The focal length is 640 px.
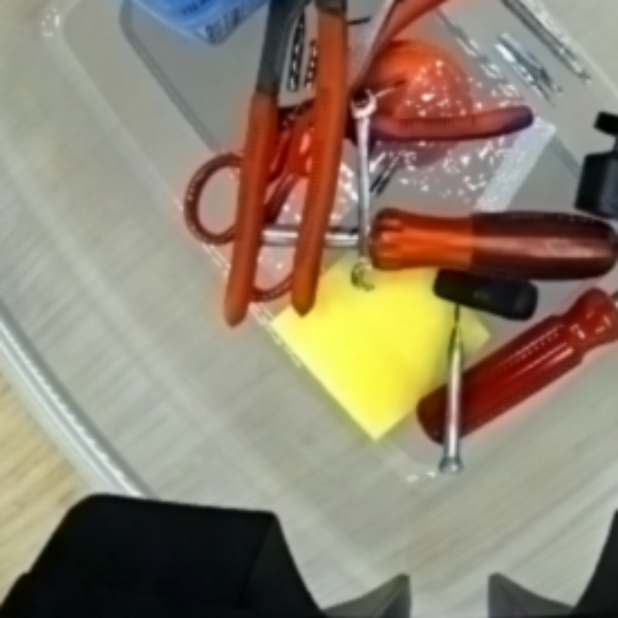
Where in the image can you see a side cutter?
(460, 128)

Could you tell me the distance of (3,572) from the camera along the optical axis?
0.385m

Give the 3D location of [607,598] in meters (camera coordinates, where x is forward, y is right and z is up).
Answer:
(0.048, 0.025, -0.026)

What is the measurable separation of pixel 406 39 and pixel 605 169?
0.366 ft

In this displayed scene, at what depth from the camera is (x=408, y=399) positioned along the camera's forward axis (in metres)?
0.296

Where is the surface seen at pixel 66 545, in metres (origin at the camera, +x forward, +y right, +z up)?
(0.049, -0.021, -0.020)

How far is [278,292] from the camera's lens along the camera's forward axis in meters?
0.300

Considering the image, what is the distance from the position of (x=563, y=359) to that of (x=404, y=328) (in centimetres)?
7.5

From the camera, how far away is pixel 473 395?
0.906 ft

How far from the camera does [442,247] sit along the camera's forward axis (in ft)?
0.871

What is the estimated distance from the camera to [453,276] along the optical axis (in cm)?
28.5

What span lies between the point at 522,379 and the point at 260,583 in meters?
0.242

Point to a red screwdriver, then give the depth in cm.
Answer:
(513, 375), 26.9 cm

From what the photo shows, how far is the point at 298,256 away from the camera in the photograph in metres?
0.267

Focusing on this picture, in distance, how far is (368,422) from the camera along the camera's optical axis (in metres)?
0.301
